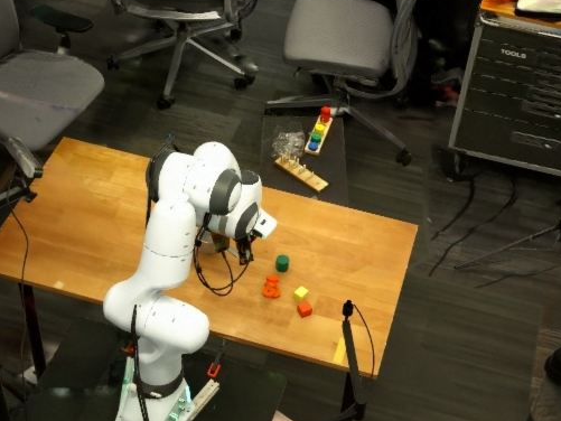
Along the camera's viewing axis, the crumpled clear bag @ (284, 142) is 12.1 feet out.
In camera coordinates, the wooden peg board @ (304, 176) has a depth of 11.9 feet.
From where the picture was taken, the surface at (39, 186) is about 10.5 feet away.
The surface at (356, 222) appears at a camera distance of 10.3 feet.
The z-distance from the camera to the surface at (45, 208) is 10.3 feet.
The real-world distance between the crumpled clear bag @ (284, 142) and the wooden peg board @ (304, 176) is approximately 0.5 feet.
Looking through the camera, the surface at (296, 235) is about 10.2 feet away.
